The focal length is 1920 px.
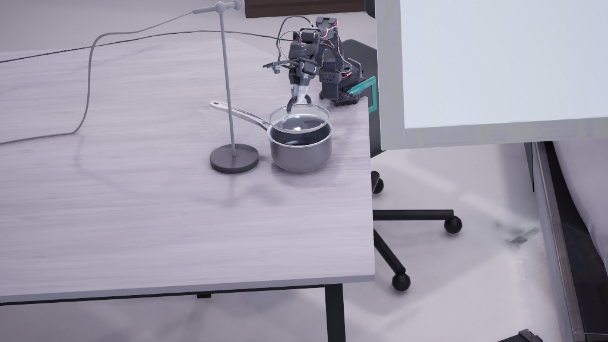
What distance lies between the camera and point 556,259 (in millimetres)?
5154

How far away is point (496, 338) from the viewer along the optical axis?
5.184m

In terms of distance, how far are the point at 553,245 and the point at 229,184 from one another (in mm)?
1104

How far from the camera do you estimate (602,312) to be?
4849 mm

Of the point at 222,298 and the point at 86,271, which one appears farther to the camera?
the point at 222,298

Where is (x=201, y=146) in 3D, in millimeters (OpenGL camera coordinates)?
(-249, 60, -4678)

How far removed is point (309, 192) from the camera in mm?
4466

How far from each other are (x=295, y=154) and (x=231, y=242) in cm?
31.8

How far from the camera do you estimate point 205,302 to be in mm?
5409

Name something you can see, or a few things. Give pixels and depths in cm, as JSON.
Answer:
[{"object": "glass lid", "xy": [297, 115], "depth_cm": 450.9}]

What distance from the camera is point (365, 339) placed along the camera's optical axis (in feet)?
17.097

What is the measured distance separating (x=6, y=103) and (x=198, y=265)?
0.958 metres

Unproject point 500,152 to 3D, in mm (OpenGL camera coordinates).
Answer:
(617, 59, -6029)

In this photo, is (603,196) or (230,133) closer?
(230,133)

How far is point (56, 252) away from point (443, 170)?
1.928 metres

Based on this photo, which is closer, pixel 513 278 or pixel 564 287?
pixel 564 287

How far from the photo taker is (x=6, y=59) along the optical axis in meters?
5.141

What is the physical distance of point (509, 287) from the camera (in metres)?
5.386
